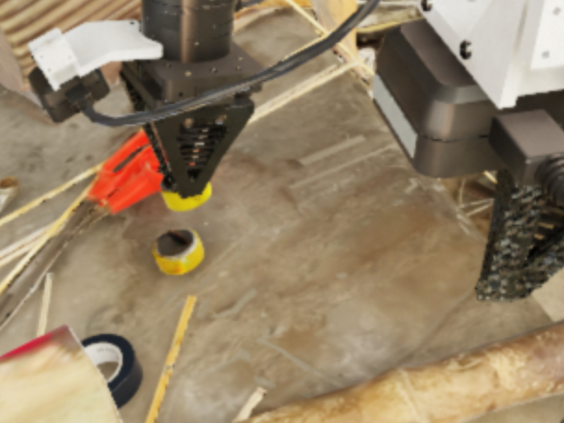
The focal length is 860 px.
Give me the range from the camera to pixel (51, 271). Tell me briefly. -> Approximately 66 cm.
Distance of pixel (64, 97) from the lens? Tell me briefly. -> 51 cm or so.
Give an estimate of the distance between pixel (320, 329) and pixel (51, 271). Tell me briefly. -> I get 23 cm.
